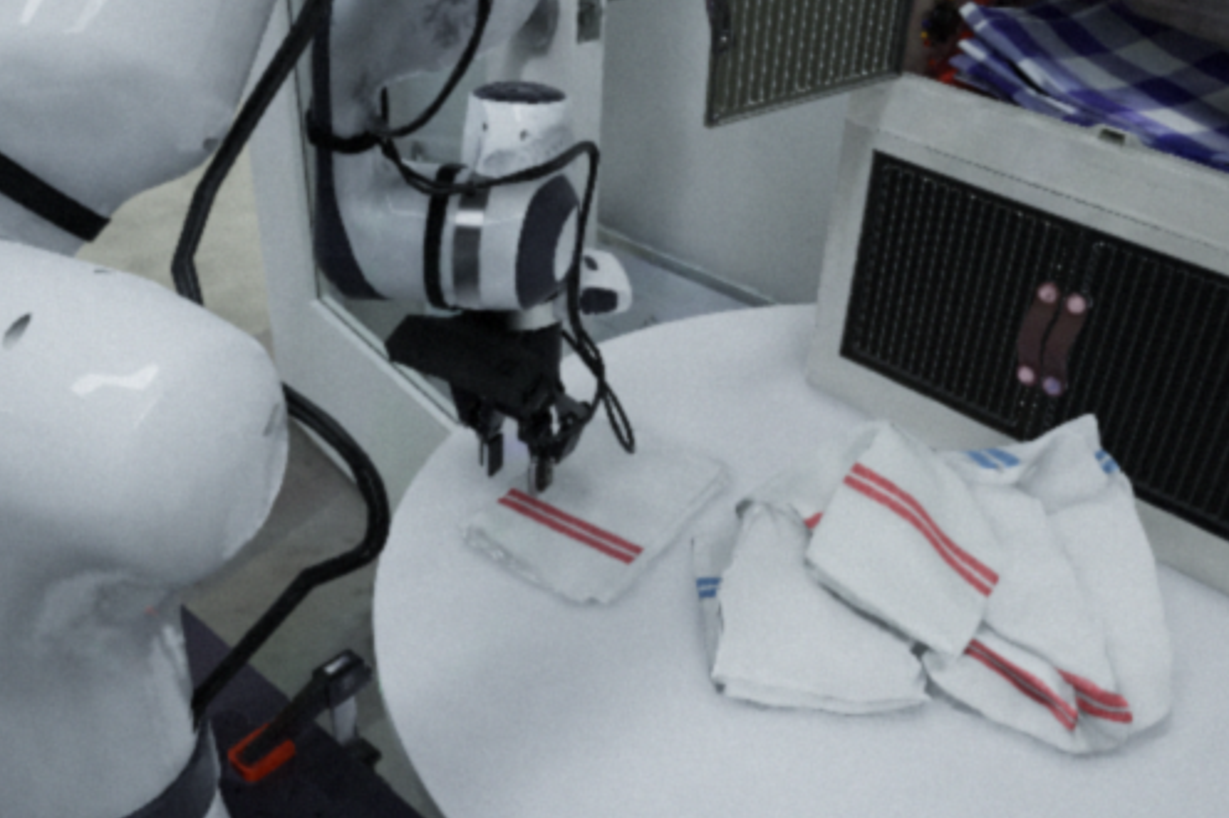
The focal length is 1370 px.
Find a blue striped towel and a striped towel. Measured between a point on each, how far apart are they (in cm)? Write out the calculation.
Blue striped towel: pixel (841, 668), depth ≈ 100.9 cm
Striped towel: pixel (1106, 633), depth ≈ 98.6 cm
Offset in the image plane ≈ 18.7 cm
Depth offset = 100.9 − 98.6 = 2.3 cm
Straight-line distance = √(offset in the image plane² + depth offset²) = √(18.7² + 2.3²) = 18.8 cm
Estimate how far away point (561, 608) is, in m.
1.095
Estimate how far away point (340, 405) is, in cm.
236.0
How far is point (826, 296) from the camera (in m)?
1.273
